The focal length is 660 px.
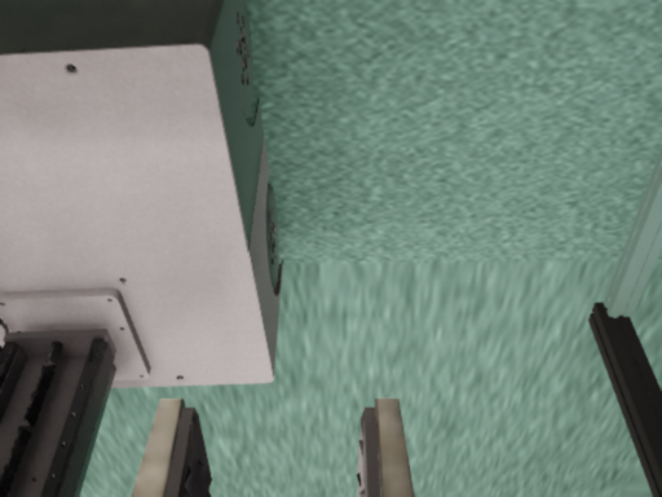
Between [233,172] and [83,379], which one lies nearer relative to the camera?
[233,172]

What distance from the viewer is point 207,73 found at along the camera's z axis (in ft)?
2.240

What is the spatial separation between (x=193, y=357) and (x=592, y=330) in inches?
33.77

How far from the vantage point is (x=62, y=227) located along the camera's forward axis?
2.714ft

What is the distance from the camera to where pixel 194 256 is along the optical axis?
86.2cm

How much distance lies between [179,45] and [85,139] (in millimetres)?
164

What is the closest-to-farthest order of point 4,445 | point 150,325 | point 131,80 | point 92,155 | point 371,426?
point 371,426, point 131,80, point 92,155, point 4,445, point 150,325

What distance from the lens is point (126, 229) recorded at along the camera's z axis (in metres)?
0.830

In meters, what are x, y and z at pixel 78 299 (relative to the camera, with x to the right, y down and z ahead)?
(-0.341, 0.069, 0.896)

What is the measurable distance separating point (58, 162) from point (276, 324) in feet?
1.516

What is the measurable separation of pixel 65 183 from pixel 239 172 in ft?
0.669

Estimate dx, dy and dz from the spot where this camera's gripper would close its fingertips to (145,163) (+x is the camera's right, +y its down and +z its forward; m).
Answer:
(-0.204, -0.133, 0.639)

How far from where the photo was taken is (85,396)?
0.822m

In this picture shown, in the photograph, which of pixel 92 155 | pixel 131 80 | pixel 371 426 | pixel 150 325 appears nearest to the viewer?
pixel 371 426

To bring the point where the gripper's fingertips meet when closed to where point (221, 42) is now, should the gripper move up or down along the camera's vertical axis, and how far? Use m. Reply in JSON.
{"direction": "up", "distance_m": 0.263}

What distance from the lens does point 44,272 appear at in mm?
882

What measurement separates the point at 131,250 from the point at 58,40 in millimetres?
277

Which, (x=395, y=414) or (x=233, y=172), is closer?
(x=395, y=414)

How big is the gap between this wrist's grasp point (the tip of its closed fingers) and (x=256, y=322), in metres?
0.838

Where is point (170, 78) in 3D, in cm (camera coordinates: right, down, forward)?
(-16.7, -17.6, 68.7)

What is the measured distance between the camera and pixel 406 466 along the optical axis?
10.5 cm

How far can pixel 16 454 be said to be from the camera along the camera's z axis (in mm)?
774

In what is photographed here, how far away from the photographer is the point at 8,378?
864 millimetres

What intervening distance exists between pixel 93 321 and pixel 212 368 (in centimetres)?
19.6

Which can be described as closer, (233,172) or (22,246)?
(233,172)

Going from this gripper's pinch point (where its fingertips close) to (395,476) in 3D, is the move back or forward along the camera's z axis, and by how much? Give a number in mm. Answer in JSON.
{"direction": "back", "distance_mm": 19}

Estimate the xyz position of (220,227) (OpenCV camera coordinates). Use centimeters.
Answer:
(-13.8, -2.7, 82.7)
